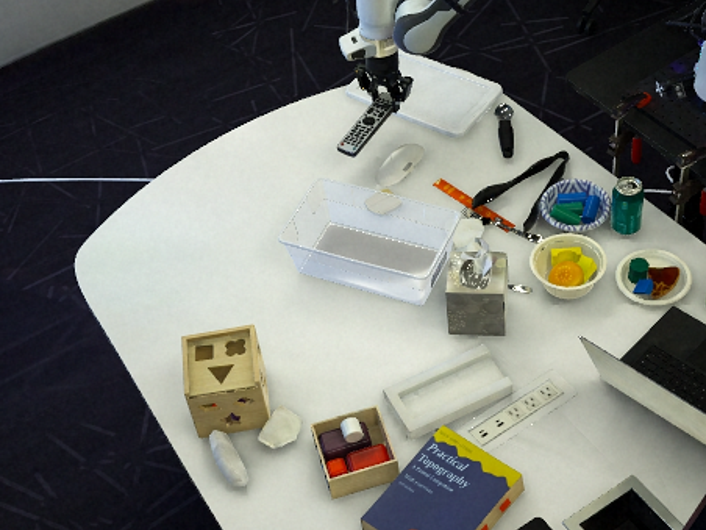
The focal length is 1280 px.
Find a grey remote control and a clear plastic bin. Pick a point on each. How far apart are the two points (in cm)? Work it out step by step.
Grey remote control: pixel (366, 127), depth ≈ 286.3 cm
Clear plastic bin: pixel (377, 244), depth ≈ 273.8 cm
Difference in the image plane ≈ 26.3 cm
Depth difference = 286.3 - 273.8 = 12.5 cm
Straight-line distance = √(difference in the image plane² + depth difference²) = √(26.3² + 12.5²) = 29.1 cm
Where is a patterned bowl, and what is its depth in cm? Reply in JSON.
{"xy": [552, 194], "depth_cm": 276.5}
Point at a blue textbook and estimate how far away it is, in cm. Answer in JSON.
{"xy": [439, 527], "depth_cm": 221.4}
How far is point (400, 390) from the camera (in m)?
2.440
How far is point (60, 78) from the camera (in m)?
4.435
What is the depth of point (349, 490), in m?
2.313
